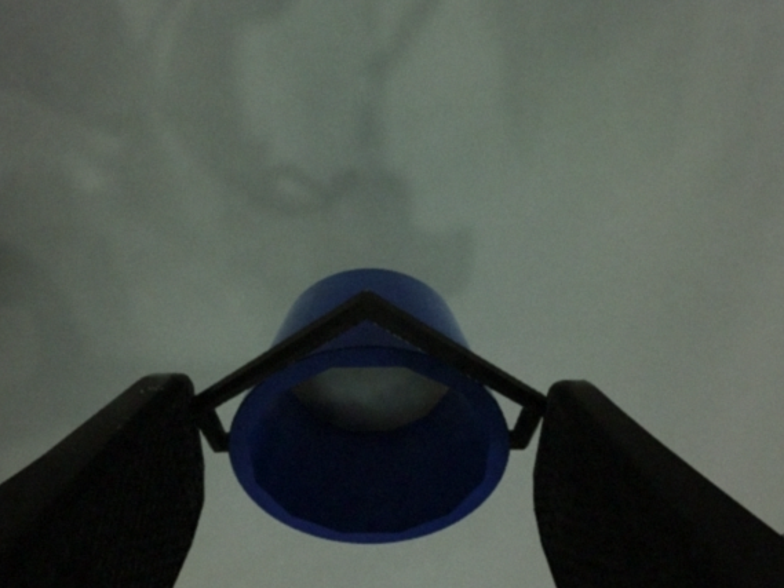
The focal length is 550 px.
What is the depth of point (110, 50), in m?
0.117
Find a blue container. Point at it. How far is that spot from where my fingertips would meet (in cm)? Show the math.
Where the fingertips would meet: at (368, 425), depth ≈ 8.3 cm
Blue container: at (379, 459), depth ≈ 10.7 cm
Ahead = object depth - fingertip depth = 10.7 - 8.3 = 2.4 cm
Right of the fingertips ≈ 0.2 cm
Down from the fingertips ≈ 1.2 cm
Straight-line distance = sqrt(ahead^2 + right^2 + down^2) = sqrt(2.4^2 + 0.2^2 + 1.2^2) = 2.7 cm
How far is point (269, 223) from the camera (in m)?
0.146
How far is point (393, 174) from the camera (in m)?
0.151
